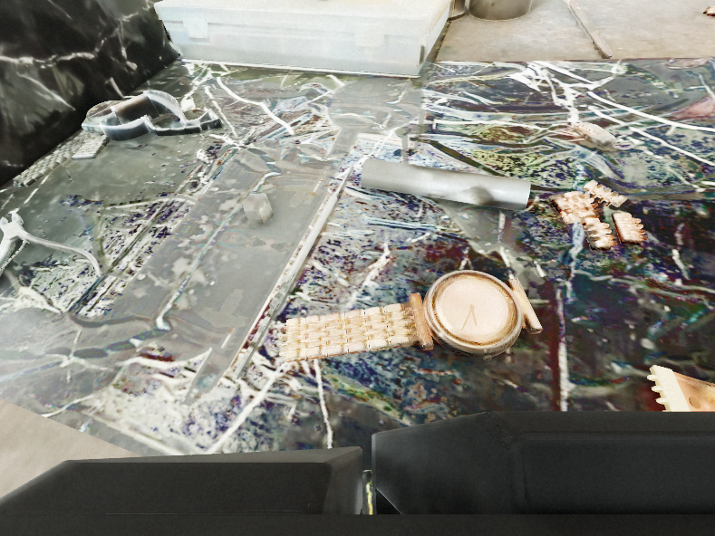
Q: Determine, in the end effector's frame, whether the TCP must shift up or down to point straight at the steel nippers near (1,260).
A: up
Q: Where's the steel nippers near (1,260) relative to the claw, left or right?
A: left
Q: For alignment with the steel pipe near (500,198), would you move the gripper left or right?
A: right
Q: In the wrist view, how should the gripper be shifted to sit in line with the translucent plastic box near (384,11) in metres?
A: 0.022 right and 0.267 up
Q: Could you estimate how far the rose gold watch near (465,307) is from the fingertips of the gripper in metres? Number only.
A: 0.088
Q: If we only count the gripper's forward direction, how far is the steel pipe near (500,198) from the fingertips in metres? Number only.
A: 0.090
